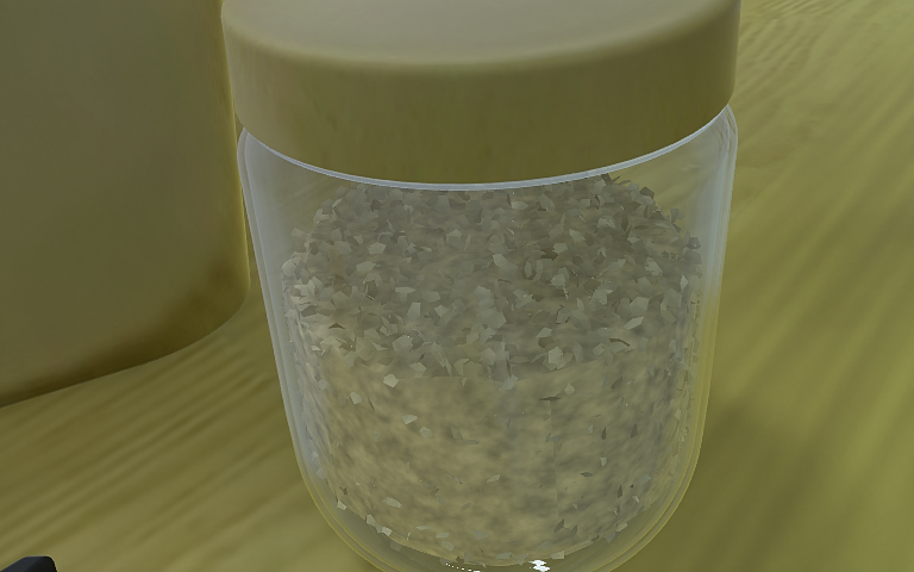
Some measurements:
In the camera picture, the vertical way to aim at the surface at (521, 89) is up.
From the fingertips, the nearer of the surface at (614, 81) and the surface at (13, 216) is the surface at (614, 81).
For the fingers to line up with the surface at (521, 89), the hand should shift 0.1 inches right.
